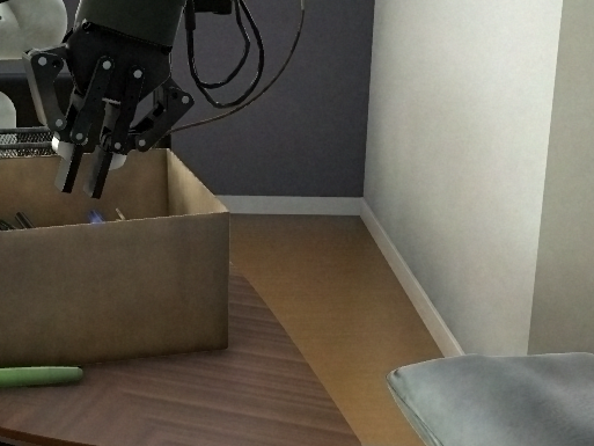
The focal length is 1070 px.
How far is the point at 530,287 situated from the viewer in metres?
2.558

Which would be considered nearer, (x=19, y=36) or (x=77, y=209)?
(x=77, y=209)

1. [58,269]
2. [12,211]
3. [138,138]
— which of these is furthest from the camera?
[12,211]

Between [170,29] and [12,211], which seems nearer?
[170,29]

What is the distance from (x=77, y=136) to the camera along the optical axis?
0.796 m

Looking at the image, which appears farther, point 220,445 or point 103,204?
point 103,204

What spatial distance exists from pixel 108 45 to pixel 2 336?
8.75 inches

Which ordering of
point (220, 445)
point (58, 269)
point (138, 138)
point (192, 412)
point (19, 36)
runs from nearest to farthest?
point (220, 445)
point (192, 412)
point (58, 269)
point (138, 138)
point (19, 36)

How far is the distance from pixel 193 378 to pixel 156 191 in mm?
281

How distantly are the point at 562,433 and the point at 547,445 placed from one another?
27 millimetres

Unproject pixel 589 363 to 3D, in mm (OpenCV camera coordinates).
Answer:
(369, 177, 1338)

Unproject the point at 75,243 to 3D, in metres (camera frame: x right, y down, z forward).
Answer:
(-0.153, 0.014, 0.744)

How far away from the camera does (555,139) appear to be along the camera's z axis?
2441 mm

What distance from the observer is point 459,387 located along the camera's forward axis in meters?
1.257

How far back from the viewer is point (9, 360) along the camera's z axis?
75.4cm

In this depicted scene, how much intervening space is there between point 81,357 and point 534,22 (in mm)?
2004

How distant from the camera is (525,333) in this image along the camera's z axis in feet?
8.525

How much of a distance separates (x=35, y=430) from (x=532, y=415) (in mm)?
658

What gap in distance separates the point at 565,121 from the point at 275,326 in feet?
5.673

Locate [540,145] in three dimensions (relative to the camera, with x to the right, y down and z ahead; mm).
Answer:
(575, -183, 2497)

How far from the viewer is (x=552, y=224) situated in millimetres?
2498

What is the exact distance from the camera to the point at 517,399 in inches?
47.43

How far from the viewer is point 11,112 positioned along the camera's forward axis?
1.479 metres
